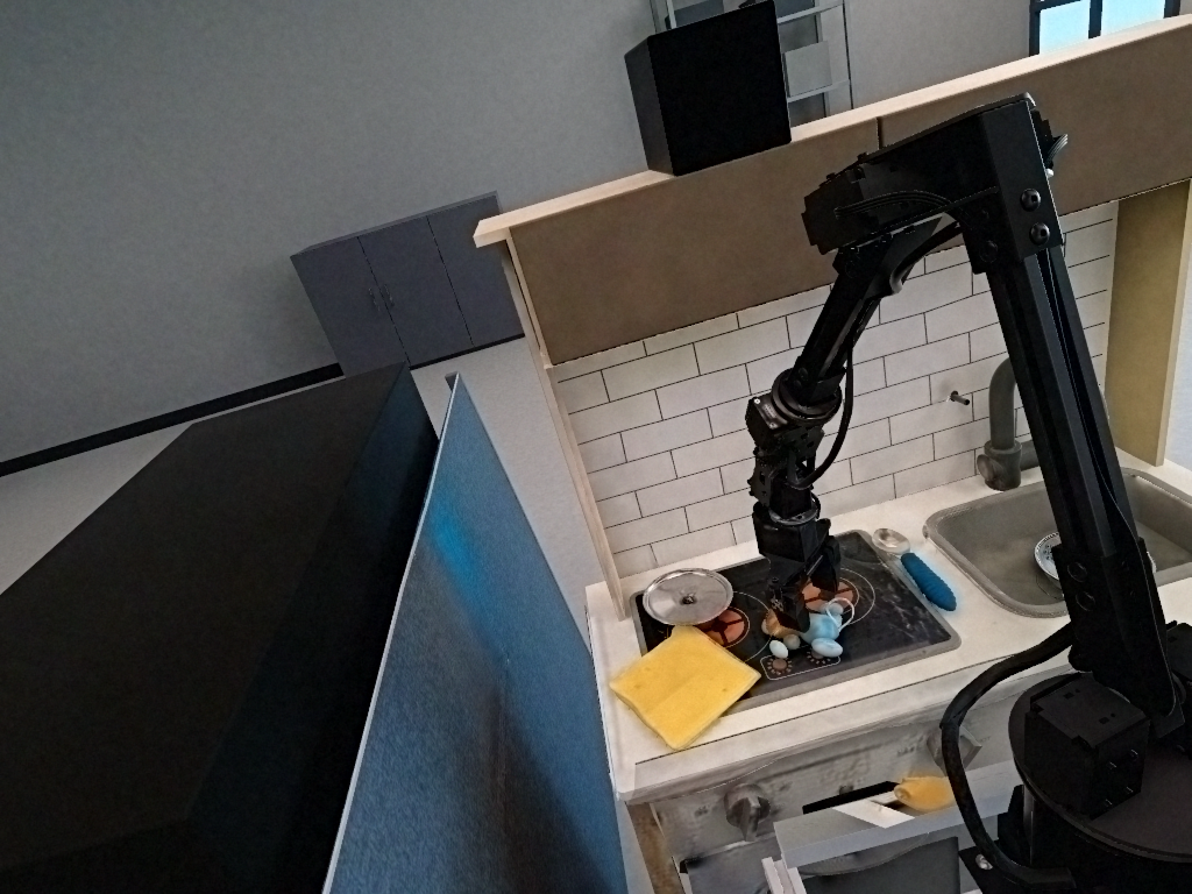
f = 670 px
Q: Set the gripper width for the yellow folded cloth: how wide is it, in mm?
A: 108 mm
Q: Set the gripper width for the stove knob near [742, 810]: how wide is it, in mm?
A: 41 mm
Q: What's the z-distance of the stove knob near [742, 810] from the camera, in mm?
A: 568 mm
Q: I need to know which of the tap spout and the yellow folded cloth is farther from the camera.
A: the tap spout
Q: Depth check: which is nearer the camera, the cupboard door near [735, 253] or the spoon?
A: the cupboard door
